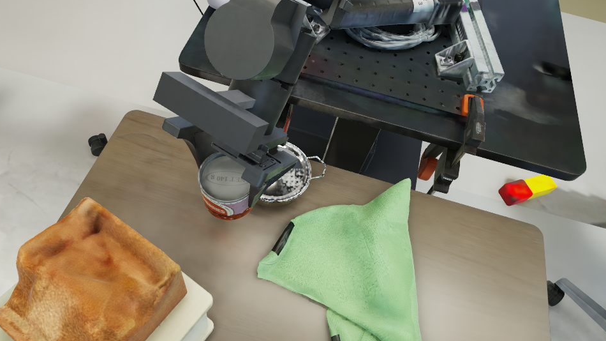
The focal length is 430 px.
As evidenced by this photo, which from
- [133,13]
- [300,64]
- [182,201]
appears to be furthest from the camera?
[133,13]

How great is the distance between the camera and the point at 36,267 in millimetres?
315

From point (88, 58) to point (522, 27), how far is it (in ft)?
4.814

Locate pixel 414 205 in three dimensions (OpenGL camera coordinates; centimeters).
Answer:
(15.8, -5.0, -61.4)

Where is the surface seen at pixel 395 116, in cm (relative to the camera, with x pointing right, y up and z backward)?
(13.1, 7.6, -61.1)

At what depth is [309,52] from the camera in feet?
1.314

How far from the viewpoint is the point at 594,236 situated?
1493mm

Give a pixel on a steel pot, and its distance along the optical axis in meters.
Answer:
(266,204), 0.568 meters

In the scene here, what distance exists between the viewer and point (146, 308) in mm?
338

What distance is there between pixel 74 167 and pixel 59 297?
3.863 feet

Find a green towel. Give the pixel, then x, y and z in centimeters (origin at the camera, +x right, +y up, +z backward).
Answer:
(369, 259), at (8.2, -11.0, -53.4)

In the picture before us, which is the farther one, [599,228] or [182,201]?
[599,228]

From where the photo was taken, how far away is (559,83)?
0.701m

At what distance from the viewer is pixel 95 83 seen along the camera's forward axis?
1.546m

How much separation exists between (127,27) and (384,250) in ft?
5.209

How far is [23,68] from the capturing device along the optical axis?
1538 mm

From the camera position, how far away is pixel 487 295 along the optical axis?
0.558 metres

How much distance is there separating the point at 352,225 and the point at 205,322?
219 mm

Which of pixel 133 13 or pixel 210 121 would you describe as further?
pixel 133 13
